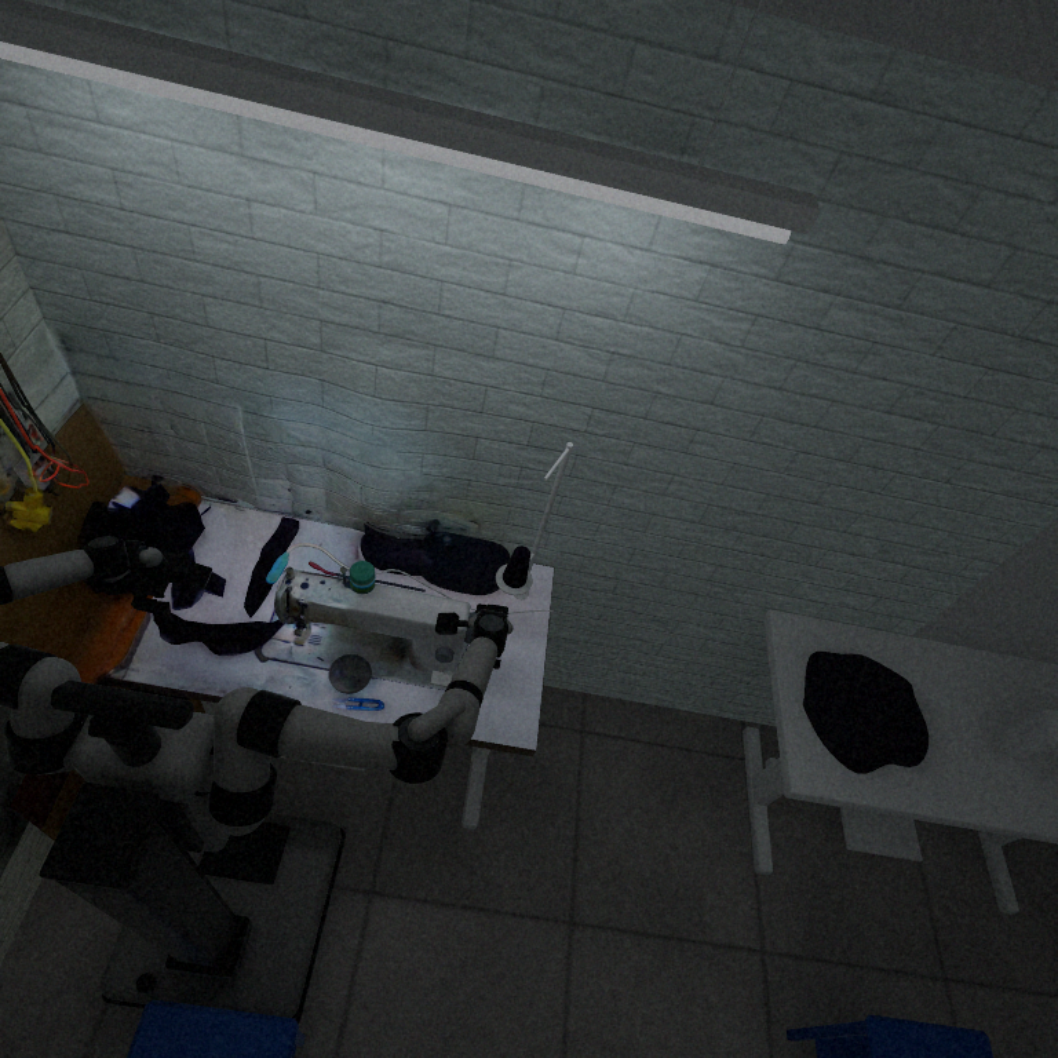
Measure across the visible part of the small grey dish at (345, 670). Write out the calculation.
True span: about 9.6 cm
Edges: (335, 688), (365, 659)
Span in the image = sqrt((365 - 335)^2 + (688 - 659)^2) = 42 px
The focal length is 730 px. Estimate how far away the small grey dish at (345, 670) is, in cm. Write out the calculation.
Distance = focal length * true span / span in the image = 730 * 9.6 / 42 = 166.9 cm
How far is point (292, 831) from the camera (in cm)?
200.1
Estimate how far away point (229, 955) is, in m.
1.74
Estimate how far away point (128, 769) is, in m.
1.07
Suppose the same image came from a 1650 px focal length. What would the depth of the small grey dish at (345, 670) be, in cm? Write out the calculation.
Distance = focal length * true span / span in the image = 1650 * 9.6 / 42 = 377.1 cm
